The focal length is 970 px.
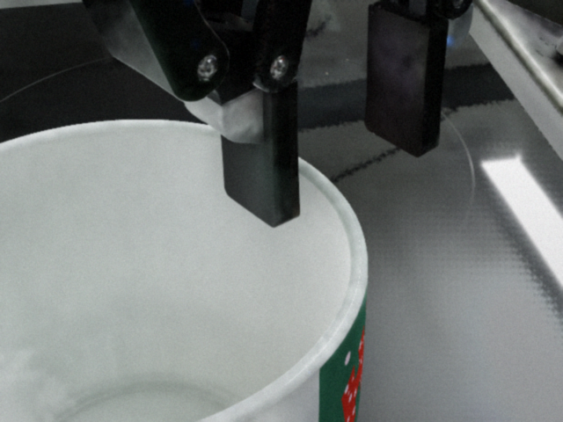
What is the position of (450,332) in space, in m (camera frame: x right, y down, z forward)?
(0.058, 0.041, 0.329)

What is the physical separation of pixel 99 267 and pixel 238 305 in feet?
0.14

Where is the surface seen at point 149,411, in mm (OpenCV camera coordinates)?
(-40, 60, 290)

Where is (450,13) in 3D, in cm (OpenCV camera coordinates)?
(4.1, -4.7, 23.3)

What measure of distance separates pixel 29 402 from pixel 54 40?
27.8 centimetres

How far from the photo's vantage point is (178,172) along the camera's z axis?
0.904 feet

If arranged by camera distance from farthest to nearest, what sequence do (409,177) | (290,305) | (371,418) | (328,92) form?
1. (328,92)
2. (409,177)
3. (371,418)
4. (290,305)

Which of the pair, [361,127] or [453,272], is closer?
[453,272]

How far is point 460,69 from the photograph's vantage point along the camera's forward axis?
0.48m

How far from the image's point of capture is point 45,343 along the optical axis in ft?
0.96

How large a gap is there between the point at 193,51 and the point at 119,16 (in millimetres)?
16

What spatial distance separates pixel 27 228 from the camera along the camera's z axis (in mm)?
276

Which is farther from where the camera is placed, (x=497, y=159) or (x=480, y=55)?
(x=480, y=55)

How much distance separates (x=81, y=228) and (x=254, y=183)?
0.247 ft

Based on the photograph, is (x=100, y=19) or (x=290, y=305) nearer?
(x=100, y=19)

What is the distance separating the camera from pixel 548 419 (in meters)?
0.30

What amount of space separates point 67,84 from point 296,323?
0.807 ft

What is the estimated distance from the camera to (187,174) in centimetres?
27.5

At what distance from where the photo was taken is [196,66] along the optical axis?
0.621ft

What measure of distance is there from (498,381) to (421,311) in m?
0.04

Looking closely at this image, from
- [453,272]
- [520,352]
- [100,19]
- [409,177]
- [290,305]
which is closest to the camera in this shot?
[100,19]

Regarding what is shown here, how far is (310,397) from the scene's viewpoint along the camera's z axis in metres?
0.20

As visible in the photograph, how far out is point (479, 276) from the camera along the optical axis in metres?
0.35
